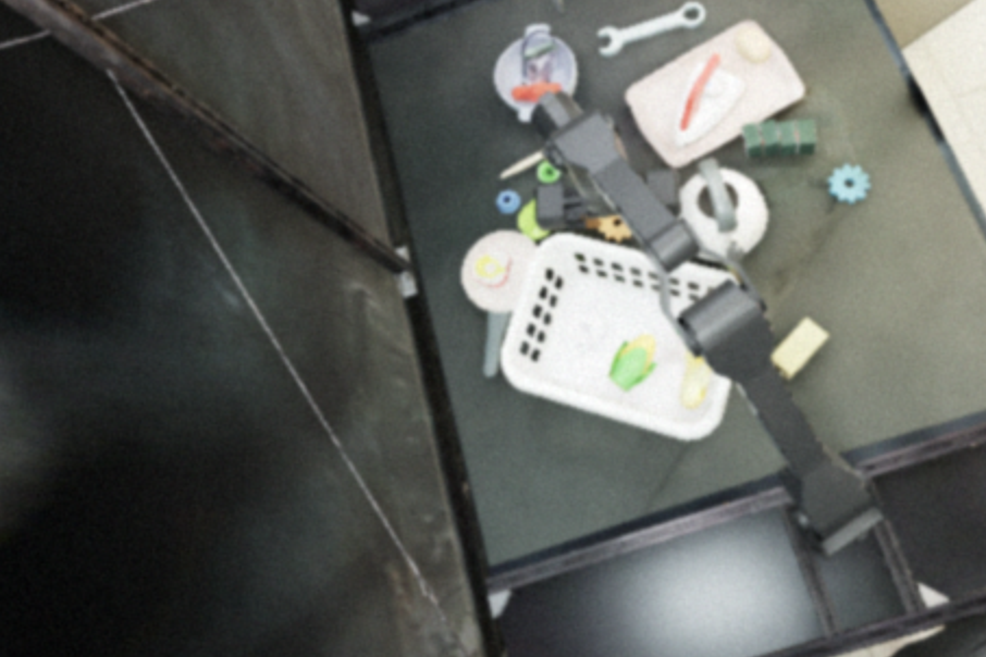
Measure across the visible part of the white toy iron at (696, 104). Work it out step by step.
Real size ≈ 10.7 cm
Endpoints: (672, 129), (727, 74)
Apparent size = √((727 − 672)² + (129 − 74)²) = 78 px
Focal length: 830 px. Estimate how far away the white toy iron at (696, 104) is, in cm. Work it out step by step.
Distance = focal length × real size / apparent size = 830 × 10.7 / 78 = 113.9 cm
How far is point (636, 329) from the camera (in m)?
1.097
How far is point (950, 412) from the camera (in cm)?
99.3
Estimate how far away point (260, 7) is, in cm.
99.6
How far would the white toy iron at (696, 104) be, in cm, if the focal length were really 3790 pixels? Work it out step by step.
Distance = focal length × real size / apparent size = 3790 × 10.7 / 78 = 519.9 cm
